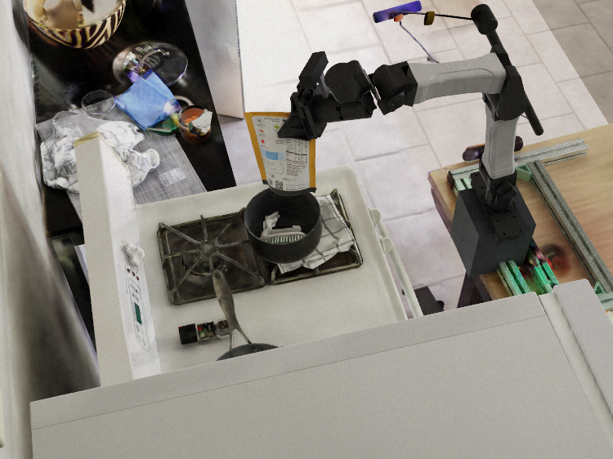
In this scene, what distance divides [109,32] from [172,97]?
0.289 metres

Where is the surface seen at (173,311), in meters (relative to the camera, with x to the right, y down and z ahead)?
(-0.288, 0.178, 1.877)

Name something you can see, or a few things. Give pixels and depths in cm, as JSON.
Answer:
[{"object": "blue cloth", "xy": [143, 109], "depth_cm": 244.3}, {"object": "black saucepan", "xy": [293, 252], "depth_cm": 183.1}, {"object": "open tin", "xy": [192, 135], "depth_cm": 236.5}, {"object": "mango pack", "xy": [281, 158], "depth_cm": 176.6}, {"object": "dark frying pan", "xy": [219, 284], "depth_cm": 177.1}]

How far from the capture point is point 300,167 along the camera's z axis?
1.758m

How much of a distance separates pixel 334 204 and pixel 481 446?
109.0 centimetres

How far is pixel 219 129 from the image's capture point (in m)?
2.423

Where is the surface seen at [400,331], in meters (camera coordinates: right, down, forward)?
(0.123, 0.133, 1.126)

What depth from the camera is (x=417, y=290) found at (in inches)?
111.85

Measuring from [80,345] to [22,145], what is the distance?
60.0 centimetres

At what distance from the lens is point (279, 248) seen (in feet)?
5.958

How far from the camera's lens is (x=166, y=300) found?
1.895m

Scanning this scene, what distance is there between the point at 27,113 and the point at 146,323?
98.4 cm

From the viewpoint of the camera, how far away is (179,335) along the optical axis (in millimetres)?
1842

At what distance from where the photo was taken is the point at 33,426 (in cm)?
105.6

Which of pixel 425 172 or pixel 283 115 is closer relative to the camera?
pixel 283 115

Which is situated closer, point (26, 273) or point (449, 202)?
point (26, 273)

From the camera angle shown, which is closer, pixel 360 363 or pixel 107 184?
pixel 360 363

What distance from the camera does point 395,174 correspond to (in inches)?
129.28
